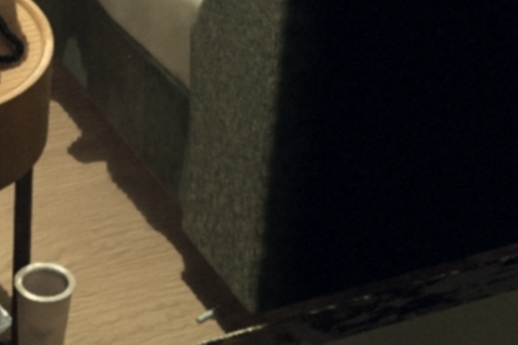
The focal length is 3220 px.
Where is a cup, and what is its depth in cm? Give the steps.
Position in the image: (34, 287)
Edges: (17, 304), (70, 304)
Size in the image = 70 - 17 = 53 px
Physical size ≈ 7.6 cm
Depth = focal length × physical size / size in the image = 3220 × 7.6 / 53 = 461.7 cm
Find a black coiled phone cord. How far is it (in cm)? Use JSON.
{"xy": [0, 21], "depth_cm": 458.4}
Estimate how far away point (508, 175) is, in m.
4.88
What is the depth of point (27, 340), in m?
4.69
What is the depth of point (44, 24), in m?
4.60
